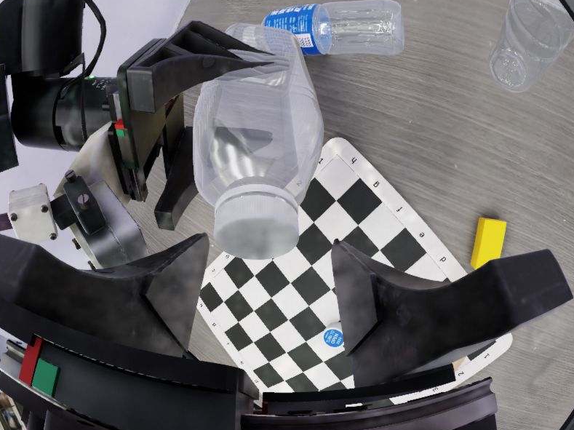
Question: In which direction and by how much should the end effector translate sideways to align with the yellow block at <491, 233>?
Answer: 20.9 cm to the right

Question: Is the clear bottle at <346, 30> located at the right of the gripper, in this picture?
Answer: yes

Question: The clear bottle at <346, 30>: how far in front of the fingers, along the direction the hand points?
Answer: around 20.4 cm

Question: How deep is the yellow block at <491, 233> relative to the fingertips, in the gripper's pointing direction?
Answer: around 3.3 cm

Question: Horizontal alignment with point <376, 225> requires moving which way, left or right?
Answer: right

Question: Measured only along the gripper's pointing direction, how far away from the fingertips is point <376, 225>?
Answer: around 9.0 cm

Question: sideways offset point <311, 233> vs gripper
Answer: 4.4 cm to the right

